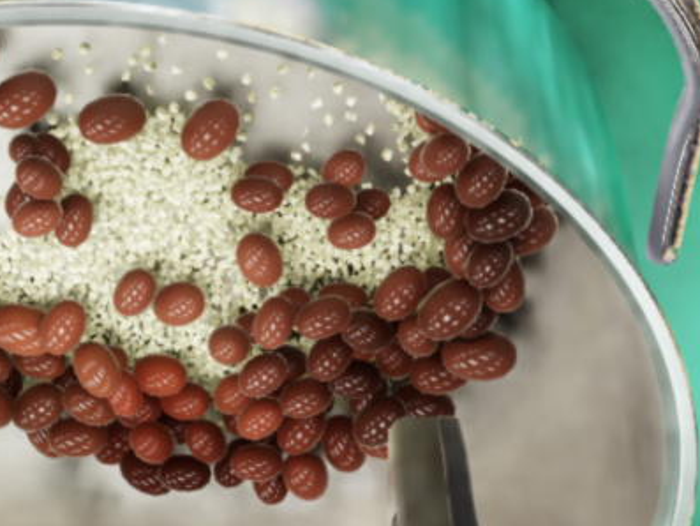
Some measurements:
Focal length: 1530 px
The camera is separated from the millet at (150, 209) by 206 millimetres.
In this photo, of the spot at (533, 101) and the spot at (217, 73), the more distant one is the spot at (217, 73).
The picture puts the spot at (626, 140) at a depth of 204 millimetres.
